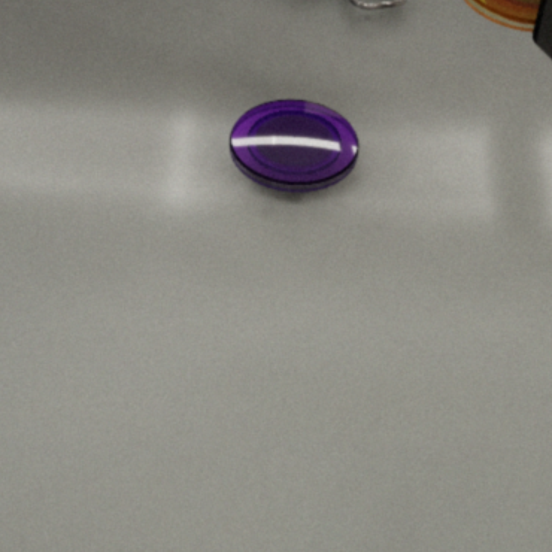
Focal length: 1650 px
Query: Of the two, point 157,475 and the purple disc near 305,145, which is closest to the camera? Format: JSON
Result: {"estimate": "point 157,475"}
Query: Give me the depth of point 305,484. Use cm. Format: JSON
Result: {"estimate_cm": 32.2}
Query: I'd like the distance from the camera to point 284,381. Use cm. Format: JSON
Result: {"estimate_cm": 34.0}
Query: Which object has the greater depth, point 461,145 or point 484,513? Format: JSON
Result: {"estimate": "point 461,145"}
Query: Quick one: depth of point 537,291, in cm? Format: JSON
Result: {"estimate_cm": 36.3}
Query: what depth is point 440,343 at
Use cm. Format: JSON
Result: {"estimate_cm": 35.0}
